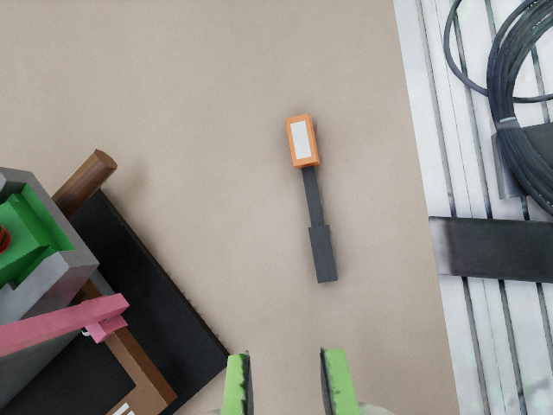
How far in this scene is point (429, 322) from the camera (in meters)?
0.234

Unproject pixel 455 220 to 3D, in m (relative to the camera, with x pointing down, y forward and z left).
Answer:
(0.012, 0.355, -0.160)

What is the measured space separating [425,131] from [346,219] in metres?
0.185

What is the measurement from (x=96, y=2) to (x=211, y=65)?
0.109 m

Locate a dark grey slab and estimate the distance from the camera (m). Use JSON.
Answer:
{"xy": [511, 186], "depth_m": 0.346}

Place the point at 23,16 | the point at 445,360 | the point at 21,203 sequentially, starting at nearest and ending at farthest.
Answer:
the point at 21,203
the point at 445,360
the point at 23,16

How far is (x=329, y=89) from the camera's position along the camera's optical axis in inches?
10.03

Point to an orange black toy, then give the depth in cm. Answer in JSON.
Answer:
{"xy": [325, 262], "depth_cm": 23.8}

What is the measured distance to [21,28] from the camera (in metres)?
0.315

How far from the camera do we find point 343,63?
0.253 meters

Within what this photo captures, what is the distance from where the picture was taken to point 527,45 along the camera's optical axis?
0.351 m

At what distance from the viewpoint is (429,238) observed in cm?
23.6

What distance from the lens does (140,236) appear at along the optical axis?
0.924 feet

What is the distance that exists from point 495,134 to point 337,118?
0.610 feet

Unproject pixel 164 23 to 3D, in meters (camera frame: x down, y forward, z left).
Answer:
(-0.131, 0.285, 0.080)

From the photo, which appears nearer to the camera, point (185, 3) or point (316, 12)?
point (316, 12)

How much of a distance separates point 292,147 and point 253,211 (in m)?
0.052

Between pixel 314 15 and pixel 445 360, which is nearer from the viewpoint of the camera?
pixel 445 360

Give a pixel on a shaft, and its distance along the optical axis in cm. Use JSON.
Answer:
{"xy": [78, 187], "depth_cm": 23.7}

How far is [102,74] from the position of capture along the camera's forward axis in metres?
0.295
